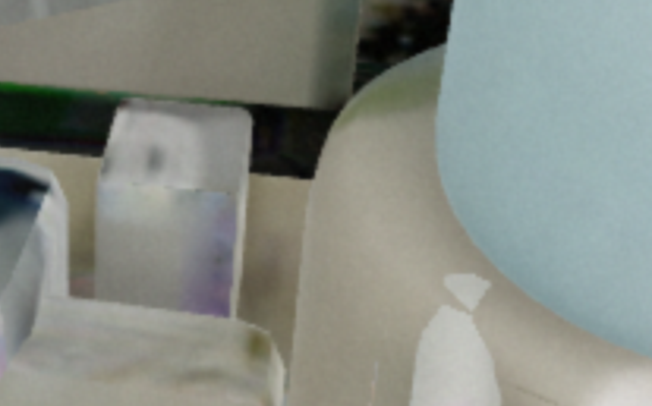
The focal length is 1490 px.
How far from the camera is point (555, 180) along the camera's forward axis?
0.150 m

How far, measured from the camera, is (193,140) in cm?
26.7

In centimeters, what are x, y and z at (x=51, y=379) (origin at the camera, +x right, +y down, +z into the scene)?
(-4.3, 2.8, 23.3)

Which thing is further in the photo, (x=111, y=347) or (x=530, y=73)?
(x=111, y=347)

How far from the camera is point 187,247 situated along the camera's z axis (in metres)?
0.263

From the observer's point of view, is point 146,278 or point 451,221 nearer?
point 451,221

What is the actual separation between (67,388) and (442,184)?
8.6cm

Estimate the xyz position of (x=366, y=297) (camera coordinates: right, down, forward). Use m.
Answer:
(0.004, 0.010, 0.164)

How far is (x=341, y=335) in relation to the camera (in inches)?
6.70

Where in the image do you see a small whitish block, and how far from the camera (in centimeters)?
(184, 259), 26.5 centimeters

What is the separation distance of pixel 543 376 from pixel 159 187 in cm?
11.7

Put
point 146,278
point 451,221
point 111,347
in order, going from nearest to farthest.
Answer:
point 451,221 → point 111,347 → point 146,278

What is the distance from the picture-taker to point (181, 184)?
0.257 meters

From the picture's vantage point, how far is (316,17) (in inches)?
14.09

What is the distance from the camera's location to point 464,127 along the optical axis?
16.3 centimetres

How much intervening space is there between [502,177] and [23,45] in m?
0.231

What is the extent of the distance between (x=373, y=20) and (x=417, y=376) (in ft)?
0.809

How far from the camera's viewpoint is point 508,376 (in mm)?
154
